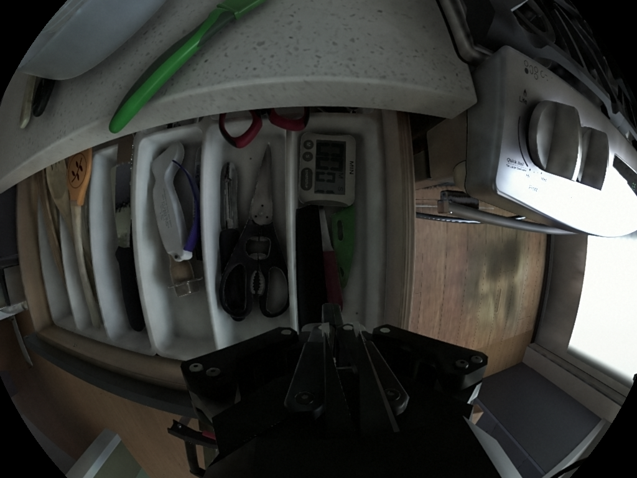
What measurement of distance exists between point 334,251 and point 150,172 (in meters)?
0.252

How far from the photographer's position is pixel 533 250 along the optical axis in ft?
3.587

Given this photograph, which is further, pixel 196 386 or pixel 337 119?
pixel 337 119

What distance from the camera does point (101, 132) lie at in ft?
0.410

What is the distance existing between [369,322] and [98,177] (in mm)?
416

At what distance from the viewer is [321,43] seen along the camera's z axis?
0.371ft

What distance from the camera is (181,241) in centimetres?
22.3

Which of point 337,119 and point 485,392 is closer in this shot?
point 337,119

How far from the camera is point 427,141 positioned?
221 mm

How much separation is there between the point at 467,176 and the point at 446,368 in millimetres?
141

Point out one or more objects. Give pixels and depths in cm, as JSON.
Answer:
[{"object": "peeler", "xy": [228, 238], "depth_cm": 25.7}, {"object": "green knife", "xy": [142, 95], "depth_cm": 9.9}, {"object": "range knob", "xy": [550, 130], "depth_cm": 9.5}, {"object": "spreader", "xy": [130, 287], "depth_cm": 24.7}, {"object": "black-handled scissors", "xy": [259, 213], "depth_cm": 26.0}, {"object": "black blade guard", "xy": [310, 281], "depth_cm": 26.0}]

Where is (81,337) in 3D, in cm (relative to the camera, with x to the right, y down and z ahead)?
(-39.3, 16.3, 23.0)

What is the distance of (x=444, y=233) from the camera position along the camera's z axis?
1052mm

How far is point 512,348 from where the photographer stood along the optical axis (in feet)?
3.790

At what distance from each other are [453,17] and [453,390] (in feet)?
0.770

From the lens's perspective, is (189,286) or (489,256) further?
(489,256)

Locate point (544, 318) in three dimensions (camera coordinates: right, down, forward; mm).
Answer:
(1615, 566, 1091)

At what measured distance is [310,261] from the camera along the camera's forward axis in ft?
0.854
